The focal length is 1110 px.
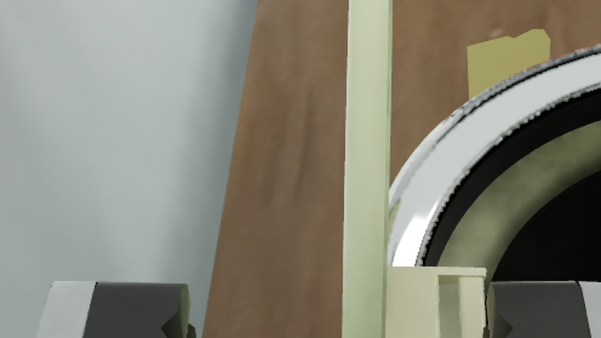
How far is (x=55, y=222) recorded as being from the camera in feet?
1.563

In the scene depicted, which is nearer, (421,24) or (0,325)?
(0,325)

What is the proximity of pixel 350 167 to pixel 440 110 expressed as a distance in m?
0.348

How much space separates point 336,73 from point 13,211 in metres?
0.148

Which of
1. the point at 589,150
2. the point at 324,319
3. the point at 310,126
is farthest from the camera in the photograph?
the point at 310,126

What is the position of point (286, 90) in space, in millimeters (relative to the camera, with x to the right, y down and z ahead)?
(-6, -35, 497)

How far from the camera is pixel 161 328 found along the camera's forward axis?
0.385ft

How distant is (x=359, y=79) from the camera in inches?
3.97

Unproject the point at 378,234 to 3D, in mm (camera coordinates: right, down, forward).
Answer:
(7, 6, 101)

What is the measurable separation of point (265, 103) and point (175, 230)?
0.097m

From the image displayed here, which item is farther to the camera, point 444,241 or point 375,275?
point 444,241

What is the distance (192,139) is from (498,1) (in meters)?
0.198

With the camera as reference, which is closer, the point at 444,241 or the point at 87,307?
the point at 87,307

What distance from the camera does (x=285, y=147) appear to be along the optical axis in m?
0.476

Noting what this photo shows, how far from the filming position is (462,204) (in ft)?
0.663

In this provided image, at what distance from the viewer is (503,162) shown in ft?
0.679

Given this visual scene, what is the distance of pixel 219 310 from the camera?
17.27 inches

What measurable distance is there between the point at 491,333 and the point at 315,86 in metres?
0.372

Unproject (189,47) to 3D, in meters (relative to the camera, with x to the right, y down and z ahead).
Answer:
(-0.061, -0.066, 0.613)

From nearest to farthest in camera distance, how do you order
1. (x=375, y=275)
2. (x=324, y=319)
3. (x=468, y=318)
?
(x=375, y=275) < (x=468, y=318) < (x=324, y=319)

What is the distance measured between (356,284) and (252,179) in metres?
0.372

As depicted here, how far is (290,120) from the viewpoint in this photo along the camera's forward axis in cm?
48.4

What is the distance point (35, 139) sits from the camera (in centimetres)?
47.7
